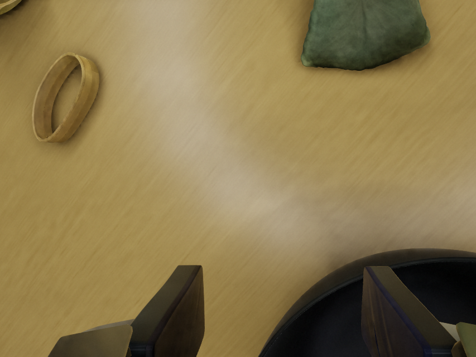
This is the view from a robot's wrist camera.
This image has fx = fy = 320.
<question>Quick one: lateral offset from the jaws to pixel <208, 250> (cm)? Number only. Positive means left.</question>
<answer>+4.2</answer>
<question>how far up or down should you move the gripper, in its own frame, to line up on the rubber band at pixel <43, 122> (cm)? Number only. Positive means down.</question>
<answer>-5.6</answer>
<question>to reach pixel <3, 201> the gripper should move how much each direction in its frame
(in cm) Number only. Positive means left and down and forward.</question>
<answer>(+17.8, -0.6, +11.5)</answer>
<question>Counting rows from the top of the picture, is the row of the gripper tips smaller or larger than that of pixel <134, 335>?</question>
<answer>smaller</answer>
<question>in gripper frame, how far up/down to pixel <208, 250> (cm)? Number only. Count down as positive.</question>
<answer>+2.2</answer>
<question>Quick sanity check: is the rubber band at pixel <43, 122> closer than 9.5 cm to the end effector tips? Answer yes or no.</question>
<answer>no</answer>
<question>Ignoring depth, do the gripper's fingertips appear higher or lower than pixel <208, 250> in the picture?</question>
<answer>lower</answer>
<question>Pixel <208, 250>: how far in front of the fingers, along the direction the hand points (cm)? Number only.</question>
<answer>10.0</answer>
